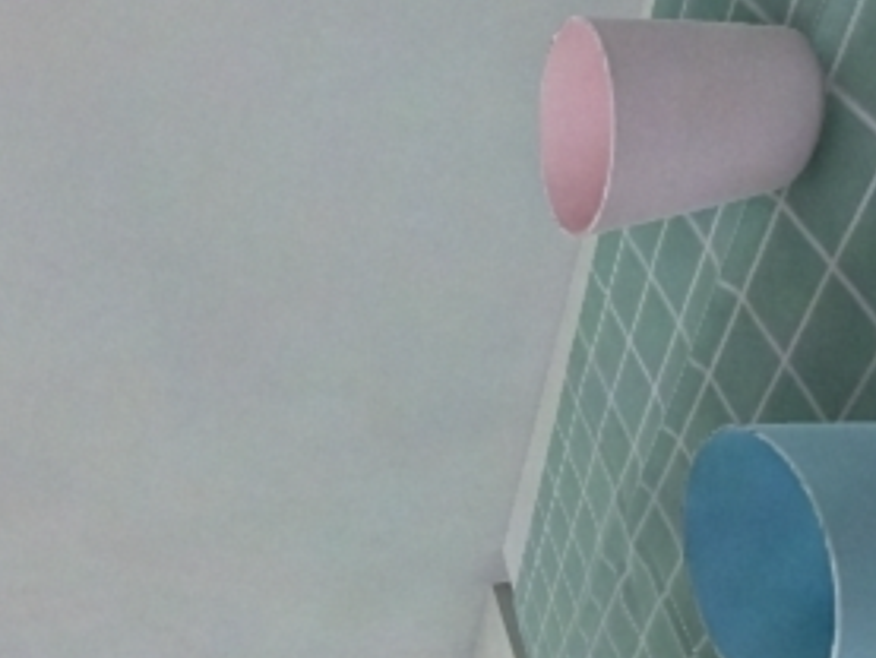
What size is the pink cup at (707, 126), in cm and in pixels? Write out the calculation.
Physical span ≈ 10.3 cm
Edges: (538, 126), (822, 126)
Span in the image = 822 − 538 = 284 px
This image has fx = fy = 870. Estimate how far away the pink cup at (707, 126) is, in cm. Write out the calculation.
Depth = focal length × physical span ÷ span in the image = 870 × 10.3 ÷ 284 = 31.6 cm
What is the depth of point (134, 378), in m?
0.58
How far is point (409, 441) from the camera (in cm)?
69.0
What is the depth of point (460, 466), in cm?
73.0
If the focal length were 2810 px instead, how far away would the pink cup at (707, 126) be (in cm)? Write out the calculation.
Depth = focal length × physical span ÷ span in the image = 2810 × 10.3 ÷ 284 = 101.9 cm
